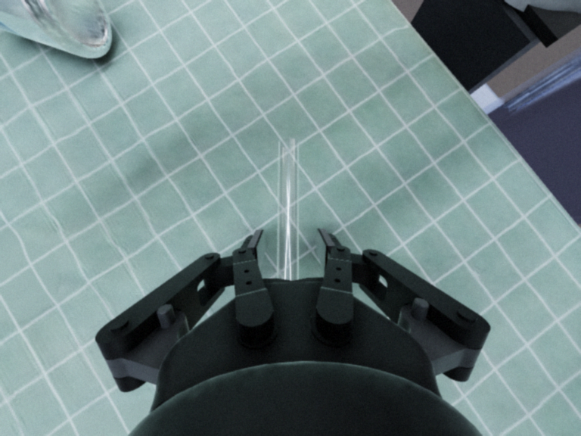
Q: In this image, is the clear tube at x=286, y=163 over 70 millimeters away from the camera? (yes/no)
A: Yes
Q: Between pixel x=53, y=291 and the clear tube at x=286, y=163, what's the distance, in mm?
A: 253 millimeters
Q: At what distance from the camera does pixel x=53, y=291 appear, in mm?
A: 166 millimeters
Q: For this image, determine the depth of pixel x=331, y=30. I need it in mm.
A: 190 millimeters
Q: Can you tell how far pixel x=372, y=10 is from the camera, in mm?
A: 193 millimeters
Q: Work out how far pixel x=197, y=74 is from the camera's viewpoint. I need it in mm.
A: 186 millimeters
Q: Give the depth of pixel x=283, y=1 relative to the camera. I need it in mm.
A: 192 millimeters
